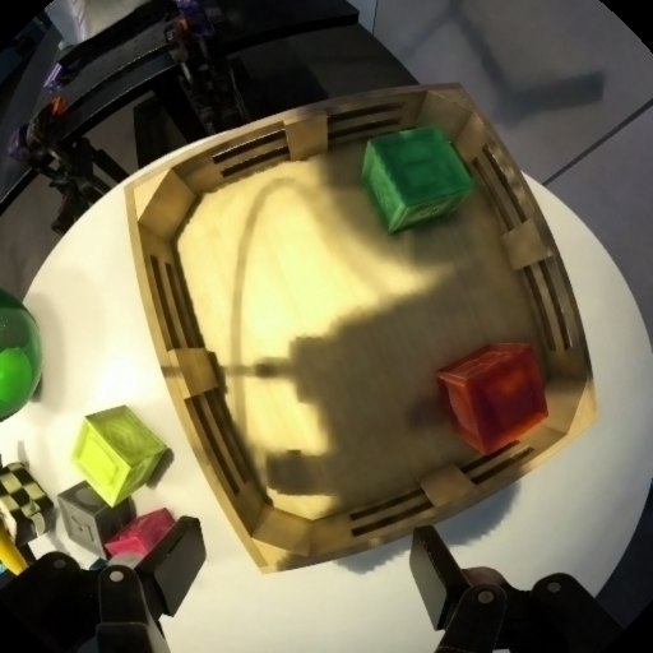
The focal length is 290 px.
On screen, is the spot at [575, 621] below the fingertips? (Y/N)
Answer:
Y
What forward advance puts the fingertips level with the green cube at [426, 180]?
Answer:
5.2 centimeters
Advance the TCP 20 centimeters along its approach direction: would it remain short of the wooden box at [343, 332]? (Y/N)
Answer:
N
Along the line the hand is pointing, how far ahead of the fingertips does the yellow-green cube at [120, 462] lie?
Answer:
6.1 centimeters
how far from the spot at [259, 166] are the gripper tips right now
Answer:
24.4 centimeters
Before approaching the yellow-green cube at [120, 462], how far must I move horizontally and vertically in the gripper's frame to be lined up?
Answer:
13.8 centimeters left, 1.2 centimeters down
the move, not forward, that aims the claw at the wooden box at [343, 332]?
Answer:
2.0 centimeters right, 8.3 centimeters up
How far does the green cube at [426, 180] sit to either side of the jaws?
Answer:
7.0 centimeters right
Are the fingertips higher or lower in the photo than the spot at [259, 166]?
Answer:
lower
